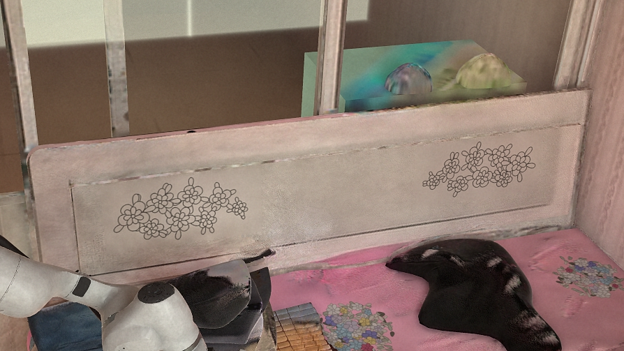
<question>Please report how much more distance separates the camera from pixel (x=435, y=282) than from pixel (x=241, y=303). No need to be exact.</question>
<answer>0.5m</answer>
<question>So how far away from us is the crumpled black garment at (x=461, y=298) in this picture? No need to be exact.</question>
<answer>2.6m</answer>
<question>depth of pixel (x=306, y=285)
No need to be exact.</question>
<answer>2.7m</answer>
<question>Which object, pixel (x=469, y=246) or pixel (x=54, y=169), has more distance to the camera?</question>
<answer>pixel (x=469, y=246)</answer>
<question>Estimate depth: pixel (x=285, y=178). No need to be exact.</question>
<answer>2.6m</answer>
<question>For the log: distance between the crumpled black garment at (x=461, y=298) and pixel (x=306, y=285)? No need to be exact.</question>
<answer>0.5m</answer>
